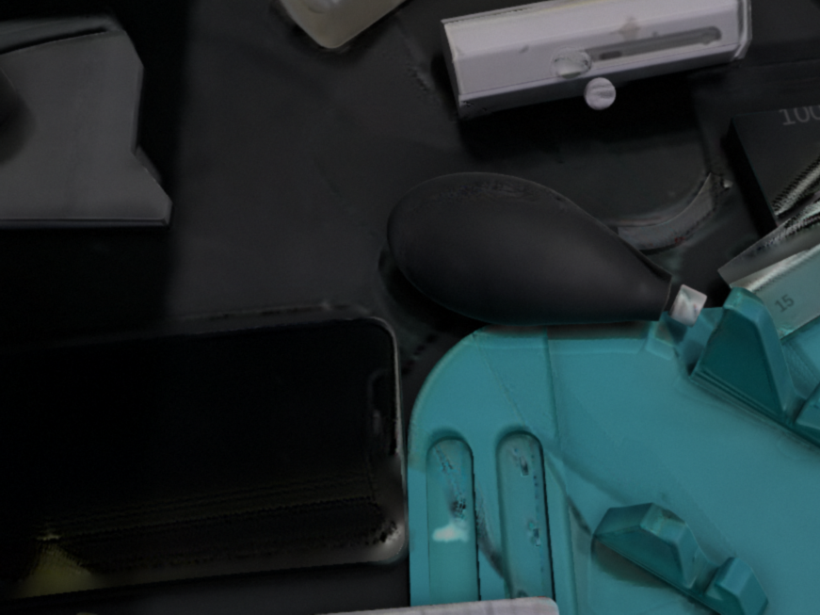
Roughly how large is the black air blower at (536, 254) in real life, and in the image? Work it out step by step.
True span ~ 8.2 cm
Edges: (386, 230), (672, 277)
Span in the image = sqrt((672 - 386)**2 + (277 - 230)**2) = 290 px
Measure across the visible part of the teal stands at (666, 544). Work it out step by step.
True span ~ 4.6 cm
Edges: (607, 510), (767, 604)
Span in the image = sqrt((767 - 607)**2 + (604 - 510)**2) = 186 px
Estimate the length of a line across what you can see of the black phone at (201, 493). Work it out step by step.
True span ~ 7.4 cm
Edges: (184, 333), (211, 585)
Span in the image = sqrt((211 - 184)**2 + (585 - 333)**2) = 253 px
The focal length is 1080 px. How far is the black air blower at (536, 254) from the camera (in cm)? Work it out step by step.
Depth = focal length * true span / span in the image = 1080 * 8.2 / 290 = 30.5 cm
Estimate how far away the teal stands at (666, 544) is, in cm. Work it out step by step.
Depth = focal length * true span / span in the image = 1080 * 4.6 / 186 = 26.7 cm
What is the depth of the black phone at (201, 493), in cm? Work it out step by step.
Depth = focal length * true span / span in the image = 1080 * 7.4 / 253 = 31.6 cm
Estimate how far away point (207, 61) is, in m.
0.380
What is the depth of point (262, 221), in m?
0.348
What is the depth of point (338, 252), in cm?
34.1
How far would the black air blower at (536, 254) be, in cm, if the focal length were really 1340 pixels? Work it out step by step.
Depth = focal length * true span / span in the image = 1340 * 8.2 / 290 = 37.9 cm
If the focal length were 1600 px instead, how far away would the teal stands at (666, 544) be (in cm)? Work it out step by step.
Depth = focal length * true span / span in the image = 1600 * 4.6 / 186 = 39.6 cm
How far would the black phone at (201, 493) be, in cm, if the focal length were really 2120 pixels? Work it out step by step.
Depth = focal length * true span / span in the image = 2120 * 7.4 / 253 = 62.0 cm
